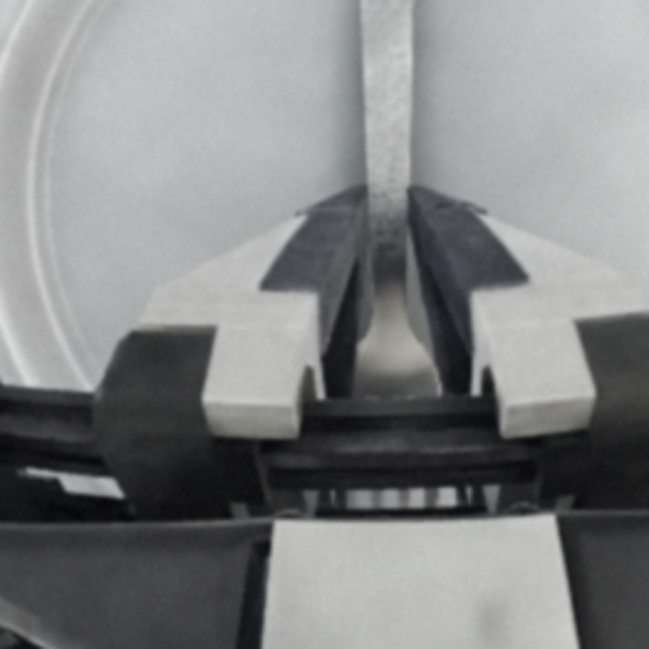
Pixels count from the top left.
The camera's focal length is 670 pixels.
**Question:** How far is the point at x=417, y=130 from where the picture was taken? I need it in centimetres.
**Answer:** Somewhere near 17.4 cm.

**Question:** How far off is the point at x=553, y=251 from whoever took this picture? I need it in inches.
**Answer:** Depth: 4.1 in.

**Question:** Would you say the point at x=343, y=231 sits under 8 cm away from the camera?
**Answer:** no

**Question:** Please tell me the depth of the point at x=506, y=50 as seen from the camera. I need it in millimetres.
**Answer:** Around 170 mm.

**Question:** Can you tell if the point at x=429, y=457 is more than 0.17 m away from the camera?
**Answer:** no

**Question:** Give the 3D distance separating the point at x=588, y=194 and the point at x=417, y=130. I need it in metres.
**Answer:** Close to 0.050 m.

